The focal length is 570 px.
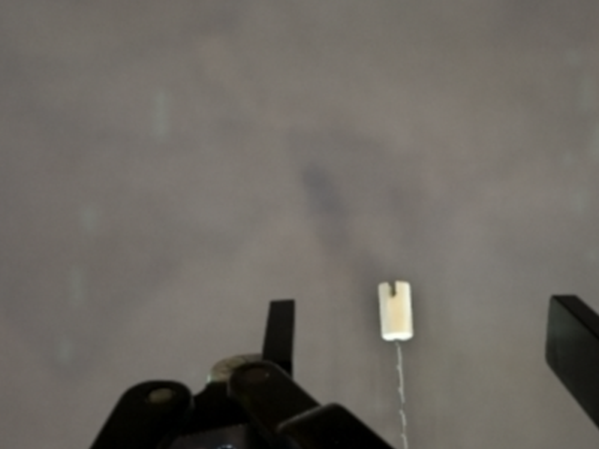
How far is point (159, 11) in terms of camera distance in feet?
1.04

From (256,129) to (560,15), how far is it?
183mm

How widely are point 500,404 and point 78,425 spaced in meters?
0.18

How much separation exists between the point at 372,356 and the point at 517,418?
0.07 m

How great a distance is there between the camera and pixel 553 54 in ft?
1.00

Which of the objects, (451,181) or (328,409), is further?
(451,181)

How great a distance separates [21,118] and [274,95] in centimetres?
13.2

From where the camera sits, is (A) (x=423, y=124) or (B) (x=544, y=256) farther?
(A) (x=423, y=124)

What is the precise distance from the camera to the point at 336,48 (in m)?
0.31

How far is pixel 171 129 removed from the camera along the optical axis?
292mm

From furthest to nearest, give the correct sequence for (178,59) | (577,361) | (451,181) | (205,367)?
(178,59) → (451,181) → (205,367) → (577,361)

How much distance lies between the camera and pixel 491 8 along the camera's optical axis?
0.31 metres

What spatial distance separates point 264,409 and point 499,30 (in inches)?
10.79

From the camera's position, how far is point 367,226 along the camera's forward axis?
0.899 feet

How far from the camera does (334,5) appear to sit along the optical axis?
0.32 meters

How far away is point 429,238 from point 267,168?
0.09m

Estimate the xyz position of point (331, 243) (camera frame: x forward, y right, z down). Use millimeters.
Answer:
(272, 15, 9)

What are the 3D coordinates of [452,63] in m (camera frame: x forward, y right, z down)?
(0.303, 0.083, -0.087)

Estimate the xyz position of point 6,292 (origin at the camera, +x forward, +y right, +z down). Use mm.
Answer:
(266, -135, 31)

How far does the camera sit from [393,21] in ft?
1.02

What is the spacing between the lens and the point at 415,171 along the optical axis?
28.3 centimetres

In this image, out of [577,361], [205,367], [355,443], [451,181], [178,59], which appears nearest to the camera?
[355,443]

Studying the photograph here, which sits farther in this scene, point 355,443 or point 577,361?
point 577,361
